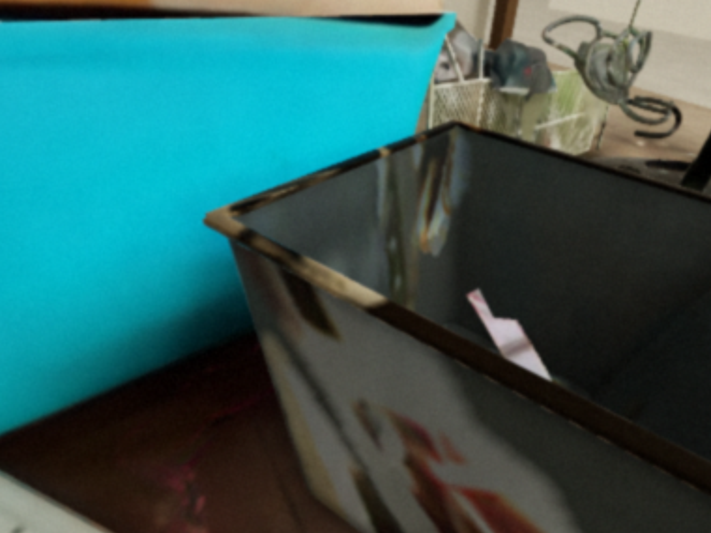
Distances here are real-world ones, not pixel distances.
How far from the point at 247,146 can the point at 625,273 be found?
0.353 m

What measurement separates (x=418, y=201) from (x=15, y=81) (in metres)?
0.278

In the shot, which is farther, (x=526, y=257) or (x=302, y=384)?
(x=526, y=257)

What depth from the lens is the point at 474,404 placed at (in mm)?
177

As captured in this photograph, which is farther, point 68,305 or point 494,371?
point 68,305

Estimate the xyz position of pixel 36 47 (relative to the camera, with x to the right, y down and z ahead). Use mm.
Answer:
(-144, -106, 223)

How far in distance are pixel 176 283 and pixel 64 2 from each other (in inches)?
7.88

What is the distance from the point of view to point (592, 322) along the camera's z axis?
0.338 m

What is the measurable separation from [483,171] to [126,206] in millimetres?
319

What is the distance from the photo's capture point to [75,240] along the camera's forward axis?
0.991ft

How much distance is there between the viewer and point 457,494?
0.205 m

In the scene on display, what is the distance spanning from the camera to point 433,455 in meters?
0.207

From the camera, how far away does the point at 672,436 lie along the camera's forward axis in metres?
0.207

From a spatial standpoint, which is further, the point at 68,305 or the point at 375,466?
the point at 68,305

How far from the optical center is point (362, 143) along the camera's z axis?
372 mm

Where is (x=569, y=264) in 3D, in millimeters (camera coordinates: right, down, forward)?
(224, -1, 351)

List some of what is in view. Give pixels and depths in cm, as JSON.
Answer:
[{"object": "black tub", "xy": [618, 296], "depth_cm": 32.4}, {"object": "grey coiled cord", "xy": [594, 62], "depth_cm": 47.5}, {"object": "white strip", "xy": [502, 333], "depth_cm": 38.6}]

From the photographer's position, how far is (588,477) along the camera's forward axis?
0.150 metres
